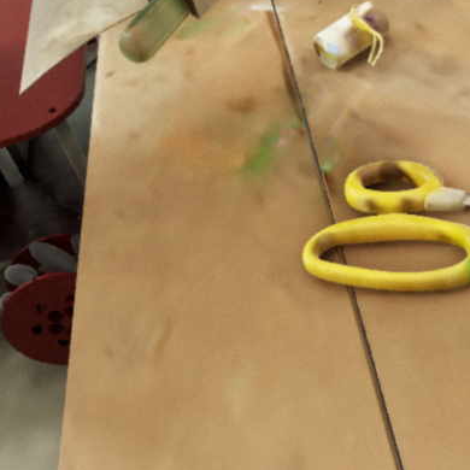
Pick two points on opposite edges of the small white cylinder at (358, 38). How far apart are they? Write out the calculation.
Actual size ≈ 5.5 cm
Edges: (325, 64), (386, 18)
Apparent size = sqrt((386 - 325)^2 + (64 - 18)^2) = 76 px
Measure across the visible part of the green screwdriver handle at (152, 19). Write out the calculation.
Actual size ≈ 2.4 cm
Edges: (142, 9), (169, 36)
Apparent size = sqrt((169 - 142)^2 + (36 - 9)^2) = 38 px
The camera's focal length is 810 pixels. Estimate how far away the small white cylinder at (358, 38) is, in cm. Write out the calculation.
Depth = focal length * actual size / apparent size = 810 * 5.5 / 76 = 58.6 cm
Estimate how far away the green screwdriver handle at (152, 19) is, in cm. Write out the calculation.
Depth = focal length * actual size / apparent size = 810 * 2.4 / 38 = 51.2 cm
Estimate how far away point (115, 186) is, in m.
0.545
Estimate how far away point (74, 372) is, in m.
0.426
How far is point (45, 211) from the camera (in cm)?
114.3
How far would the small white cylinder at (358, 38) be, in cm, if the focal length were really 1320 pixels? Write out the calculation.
Depth = focal length * actual size / apparent size = 1320 * 5.5 / 76 = 95.5 cm
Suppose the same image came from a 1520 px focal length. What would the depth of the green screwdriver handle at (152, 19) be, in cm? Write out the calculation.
Depth = focal length * actual size / apparent size = 1520 * 2.4 / 38 = 96.0 cm
